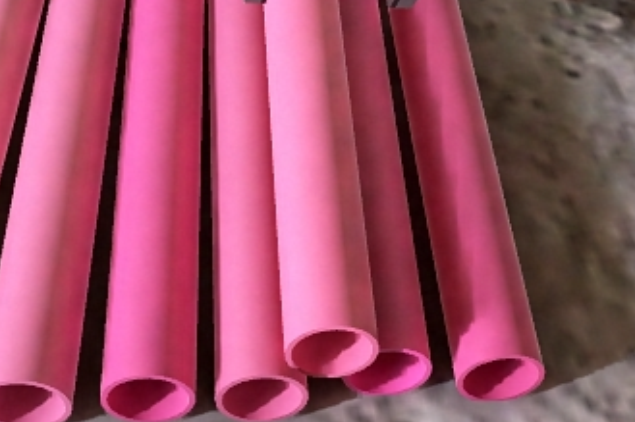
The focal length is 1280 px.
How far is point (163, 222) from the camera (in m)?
0.362
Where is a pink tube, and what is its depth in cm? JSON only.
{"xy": [161, 272], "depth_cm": 35.1}
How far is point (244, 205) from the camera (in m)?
0.371
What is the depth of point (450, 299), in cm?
36.6
